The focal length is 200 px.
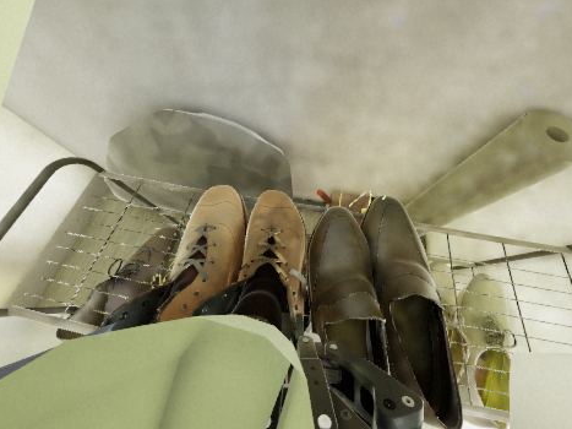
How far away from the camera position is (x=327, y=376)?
0.431 ft

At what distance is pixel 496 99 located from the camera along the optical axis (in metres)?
0.38

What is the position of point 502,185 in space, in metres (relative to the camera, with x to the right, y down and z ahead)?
(0.477, -0.063, 0.422)

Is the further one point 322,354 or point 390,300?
point 390,300

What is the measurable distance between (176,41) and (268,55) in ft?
0.59

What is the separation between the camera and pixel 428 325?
0.953ft

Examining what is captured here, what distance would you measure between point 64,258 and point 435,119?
56.32 inches

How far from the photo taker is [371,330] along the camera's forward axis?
0.895 feet

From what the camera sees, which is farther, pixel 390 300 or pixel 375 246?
pixel 375 246

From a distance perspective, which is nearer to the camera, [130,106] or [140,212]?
[130,106]

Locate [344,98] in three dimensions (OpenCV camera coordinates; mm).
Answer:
(131, -255, 431)

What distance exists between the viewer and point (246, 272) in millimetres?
234

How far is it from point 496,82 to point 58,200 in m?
1.41

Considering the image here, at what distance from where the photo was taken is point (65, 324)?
1.064ft

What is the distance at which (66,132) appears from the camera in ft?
2.34

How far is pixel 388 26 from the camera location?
1.018ft

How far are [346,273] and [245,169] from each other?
39.5cm
